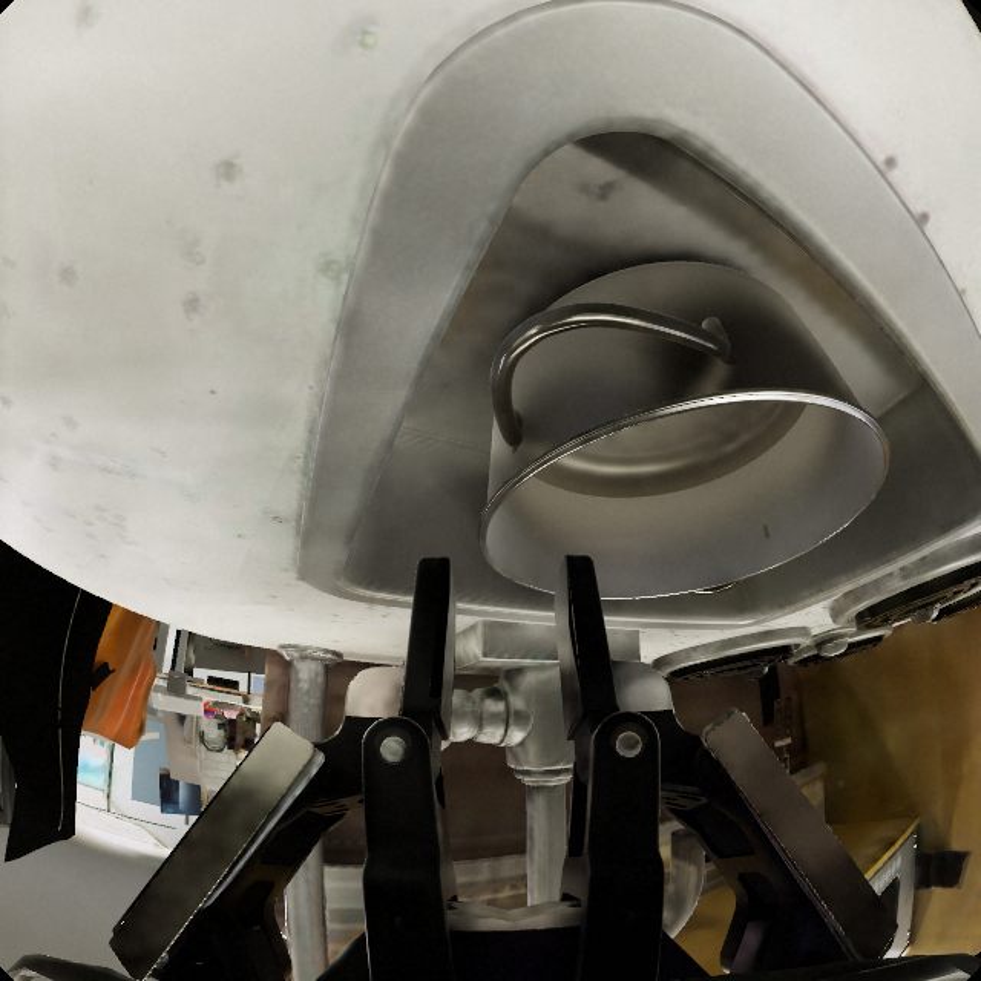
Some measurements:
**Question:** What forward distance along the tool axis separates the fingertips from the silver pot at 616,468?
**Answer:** 9cm

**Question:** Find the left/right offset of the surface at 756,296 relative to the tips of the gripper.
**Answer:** Right by 7cm

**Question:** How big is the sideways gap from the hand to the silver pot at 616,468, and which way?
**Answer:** Right by 5cm

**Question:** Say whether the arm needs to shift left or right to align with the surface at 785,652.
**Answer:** Right

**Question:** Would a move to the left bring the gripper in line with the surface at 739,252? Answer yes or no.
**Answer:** No

